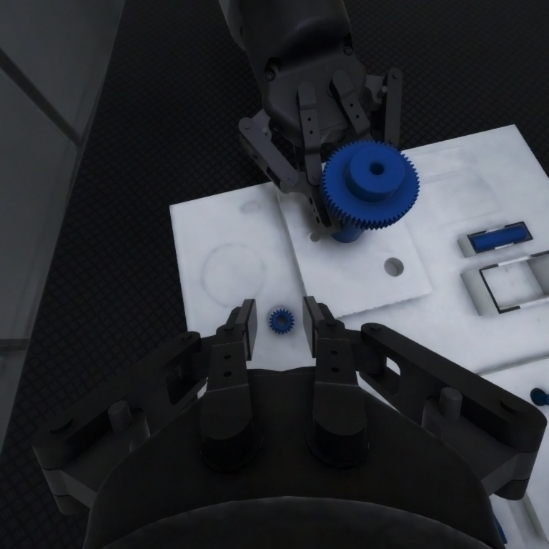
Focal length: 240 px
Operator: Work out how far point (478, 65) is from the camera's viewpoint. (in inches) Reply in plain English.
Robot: 11.3 in or so.
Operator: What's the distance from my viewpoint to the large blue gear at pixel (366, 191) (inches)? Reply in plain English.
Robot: Approximately 5.5 in.
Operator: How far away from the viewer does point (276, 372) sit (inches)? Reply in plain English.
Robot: Looks like 3.3 in.
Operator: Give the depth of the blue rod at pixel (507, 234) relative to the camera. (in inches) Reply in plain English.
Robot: Around 8.3 in.
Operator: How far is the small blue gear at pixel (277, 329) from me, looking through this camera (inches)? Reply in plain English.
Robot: Somewhere near 7.9 in.
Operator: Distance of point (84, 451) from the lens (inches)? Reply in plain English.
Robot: 2.5 in or so.
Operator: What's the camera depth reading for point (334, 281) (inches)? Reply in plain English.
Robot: 8.2 in.
